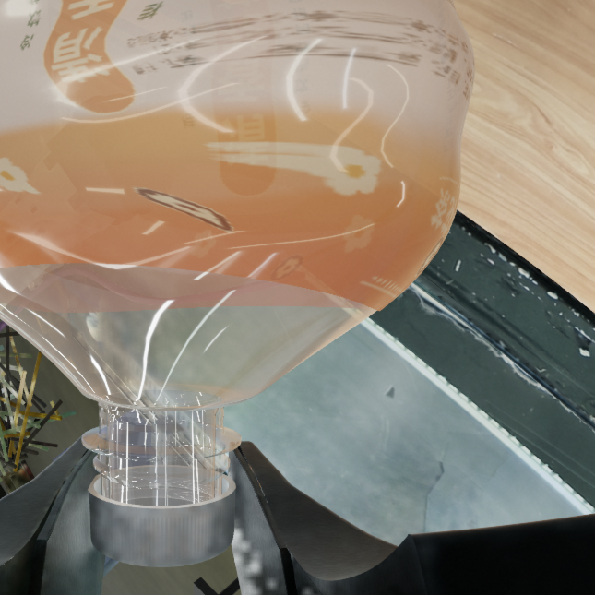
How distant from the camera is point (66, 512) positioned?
3.51 inches

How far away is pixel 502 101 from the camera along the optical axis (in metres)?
0.341

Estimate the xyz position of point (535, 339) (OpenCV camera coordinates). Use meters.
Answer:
(0.162, 0.026, 0.391)

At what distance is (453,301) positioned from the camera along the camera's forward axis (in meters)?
0.429

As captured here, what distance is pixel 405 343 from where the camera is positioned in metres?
0.473

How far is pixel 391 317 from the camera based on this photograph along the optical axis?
473 mm

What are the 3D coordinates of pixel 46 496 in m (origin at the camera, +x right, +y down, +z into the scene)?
(-0.041, 0.033, 0.090)

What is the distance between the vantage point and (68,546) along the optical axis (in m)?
0.088

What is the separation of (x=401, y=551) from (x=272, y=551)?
0.051 metres

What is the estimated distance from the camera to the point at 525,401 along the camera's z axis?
411 millimetres

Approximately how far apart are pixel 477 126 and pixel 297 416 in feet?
1.190

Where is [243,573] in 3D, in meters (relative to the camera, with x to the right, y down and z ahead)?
(-0.010, 0.058, 0.120)

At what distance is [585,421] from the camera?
1.249 ft

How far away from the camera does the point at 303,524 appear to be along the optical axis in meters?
0.085
